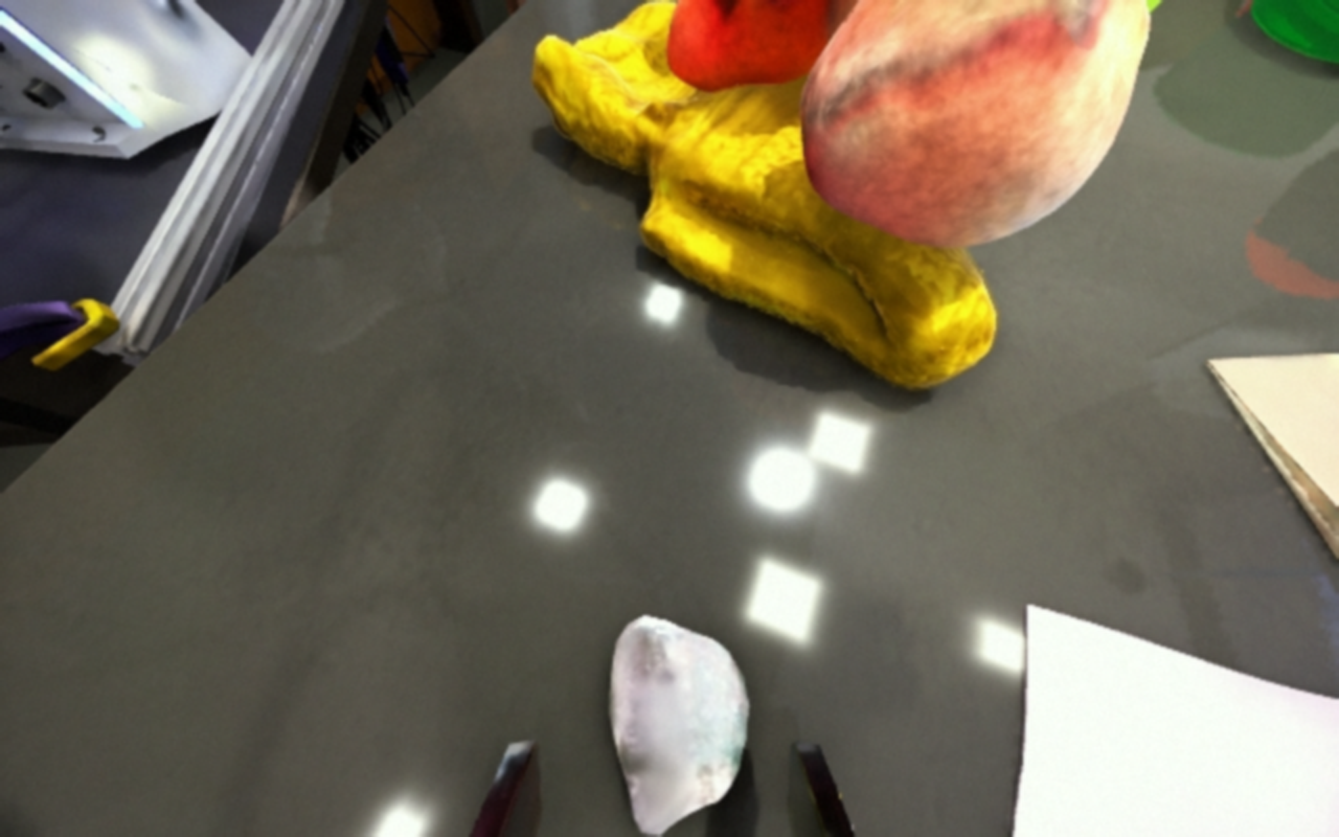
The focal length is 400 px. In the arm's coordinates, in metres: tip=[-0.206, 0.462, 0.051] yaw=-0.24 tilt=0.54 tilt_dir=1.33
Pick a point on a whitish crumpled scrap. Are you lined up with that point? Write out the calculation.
Whitish crumpled scrap: pixel (668, 683)
Spot straight below the gripper: (665, 733)
Gap right in the picture ≈ 0.000 m
Gap up in the picture ≈ 0.012 m
Picture right, in the arm's axes = (cos(yaw), sin(yaw)) = (cos(-0.24), sin(-0.24)) = (0.971, -0.238)
Picture up, in the arm's axes = (-sin(yaw), cos(yaw)) = (0.238, 0.971)
Move = gap right × picture right + gap up × picture up = 0.000 × (0.971, -0.238) + 0.012 × (0.238, 0.971) = (0.003, 0.012) m
New position = tip + move = (-0.206, 0.462) + (0.003, 0.012) = (-0.203, 0.474) m
Length of the move = √(0.003² + 0.012²) = 0.012 m
Lined up (within 0.02 m)? 0.012 < 0.02, so yes
